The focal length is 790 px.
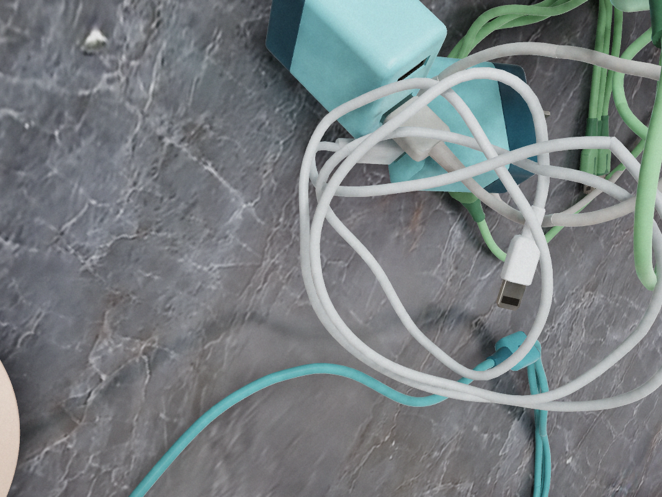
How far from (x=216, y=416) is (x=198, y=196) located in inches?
2.89

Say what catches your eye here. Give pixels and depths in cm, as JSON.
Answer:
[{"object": "coiled white cable", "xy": [533, 240], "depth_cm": 20.2}, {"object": "white charging cable", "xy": [499, 52], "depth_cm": 20.9}, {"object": "teal charging cable", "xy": [344, 371], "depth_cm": 28.0}]

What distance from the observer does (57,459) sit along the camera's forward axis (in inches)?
10.19

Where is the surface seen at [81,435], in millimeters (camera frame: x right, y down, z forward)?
(-83, 62, 262)

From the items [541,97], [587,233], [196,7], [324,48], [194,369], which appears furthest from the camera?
[587,233]

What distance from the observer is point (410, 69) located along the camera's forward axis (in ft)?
0.74

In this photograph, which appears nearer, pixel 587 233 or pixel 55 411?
pixel 55 411

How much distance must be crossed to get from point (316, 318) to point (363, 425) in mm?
61

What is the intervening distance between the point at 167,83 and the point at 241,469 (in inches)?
5.88

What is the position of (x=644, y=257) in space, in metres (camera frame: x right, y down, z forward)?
(0.066, 0.002, 0.169)

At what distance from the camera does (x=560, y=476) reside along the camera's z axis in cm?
44.6

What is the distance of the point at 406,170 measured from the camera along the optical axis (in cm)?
25.8

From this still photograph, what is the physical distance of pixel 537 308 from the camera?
395 millimetres

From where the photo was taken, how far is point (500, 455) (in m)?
0.41

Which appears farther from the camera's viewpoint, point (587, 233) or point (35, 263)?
point (587, 233)

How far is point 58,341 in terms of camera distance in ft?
0.82

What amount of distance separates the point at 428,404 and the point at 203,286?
9.6cm

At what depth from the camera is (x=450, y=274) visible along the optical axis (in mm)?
350
